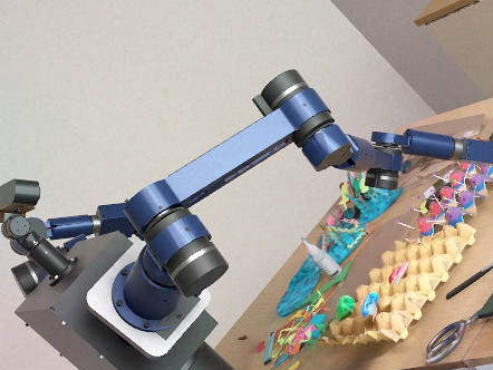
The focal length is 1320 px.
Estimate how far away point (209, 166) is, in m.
2.049
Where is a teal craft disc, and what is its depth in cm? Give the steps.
Position in the image: (373, 213)
Edge pixels: (341, 196), (385, 214)
Size in the image = √((385 - 341)² + (214 - 196)²) = 48 px
Physical size ≈ 12.1 cm
Depth = focal length · physical size / size in the image = 1320 · 12.1 / 48 = 332.8 cm
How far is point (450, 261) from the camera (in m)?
2.593
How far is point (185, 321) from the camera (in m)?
2.208
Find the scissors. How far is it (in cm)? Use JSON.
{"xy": [453, 338], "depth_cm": 234.7}
